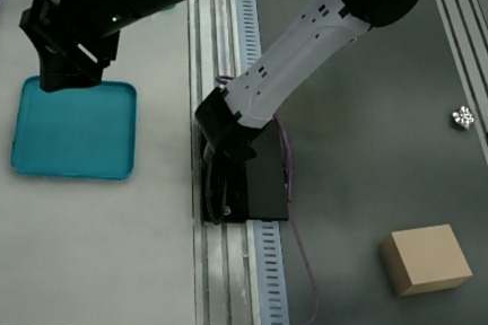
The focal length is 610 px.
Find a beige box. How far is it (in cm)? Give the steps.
Position in the image: (409, 263)
Edges: (385, 266), (461, 253)
Apparent size = √((461 − 385)² + (266 − 253)²) = 77 px
Real size ≈ 10.5 cm
Depth = focal length × real size / apparent size = 610 × 10.5 / 77 = 83.2 cm
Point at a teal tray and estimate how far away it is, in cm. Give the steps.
Position in the image: (87, 131)
Edges: (15, 124), (135, 132)
Apparent size = √((135 − 15)² + (132 − 124)²) = 120 px
Real size ≈ 18.5 cm
Depth = focal length × real size / apparent size = 610 × 18.5 / 120 = 94.0 cm
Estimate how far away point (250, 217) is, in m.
0.901
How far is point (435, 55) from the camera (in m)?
1.129
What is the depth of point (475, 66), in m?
1.128
